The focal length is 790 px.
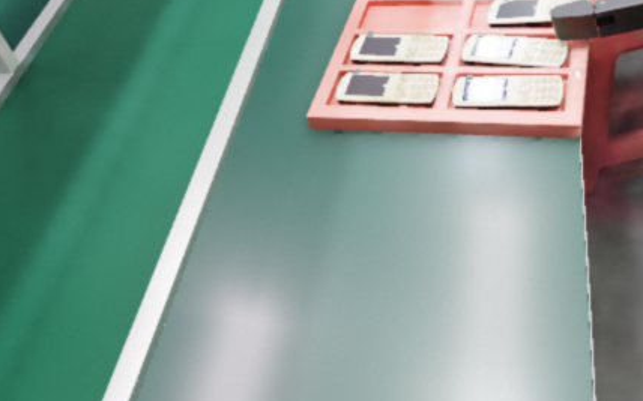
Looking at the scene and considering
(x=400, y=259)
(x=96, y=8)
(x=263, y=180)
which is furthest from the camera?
(x=96, y=8)

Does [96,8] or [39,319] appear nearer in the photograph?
[39,319]

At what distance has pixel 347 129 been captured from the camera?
40.23 inches

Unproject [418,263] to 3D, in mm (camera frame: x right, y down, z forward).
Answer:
(106, 68, 856)

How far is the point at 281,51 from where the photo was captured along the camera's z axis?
1.170 meters

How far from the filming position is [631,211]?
176.9cm

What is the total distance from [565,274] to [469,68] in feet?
1.084

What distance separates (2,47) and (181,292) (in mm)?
596

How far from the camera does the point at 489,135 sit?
0.957m

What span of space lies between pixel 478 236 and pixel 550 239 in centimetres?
7.7

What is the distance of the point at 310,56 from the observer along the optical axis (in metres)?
1.147

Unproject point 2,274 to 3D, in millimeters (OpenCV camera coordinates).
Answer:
(-395, 90, 1002)

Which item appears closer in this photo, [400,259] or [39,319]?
[400,259]

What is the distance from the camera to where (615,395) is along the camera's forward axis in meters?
1.502

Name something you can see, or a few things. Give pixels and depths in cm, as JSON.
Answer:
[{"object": "red slotted tray", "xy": [445, 119], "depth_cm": 96.2}]

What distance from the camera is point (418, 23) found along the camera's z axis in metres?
1.121

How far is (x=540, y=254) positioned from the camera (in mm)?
827

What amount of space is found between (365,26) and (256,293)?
46.6 cm
